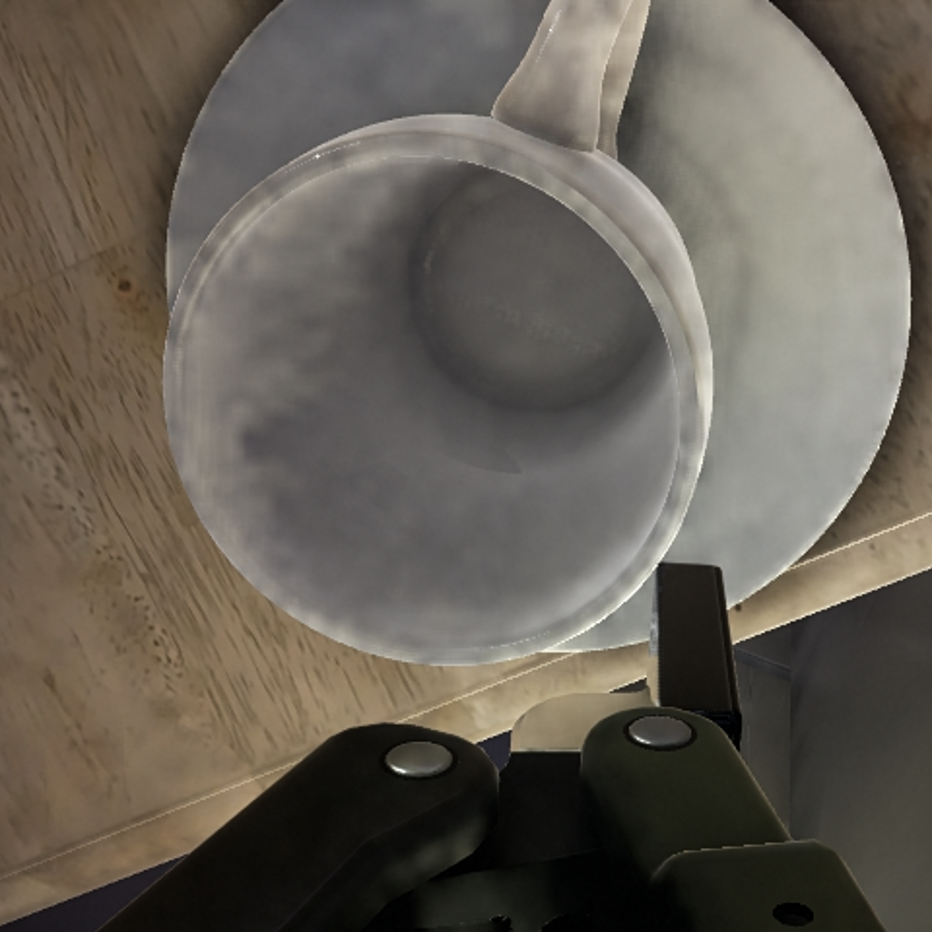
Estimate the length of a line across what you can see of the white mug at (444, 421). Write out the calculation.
True span ≈ 9.6 cm
Edge pixels: (391, 120), (488, 663)
Span in pixels = √((488 − 391)² + (663 − 120)²) = 552 px
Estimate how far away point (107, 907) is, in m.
1.554
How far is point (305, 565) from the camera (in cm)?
29.4
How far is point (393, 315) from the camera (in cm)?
36.6
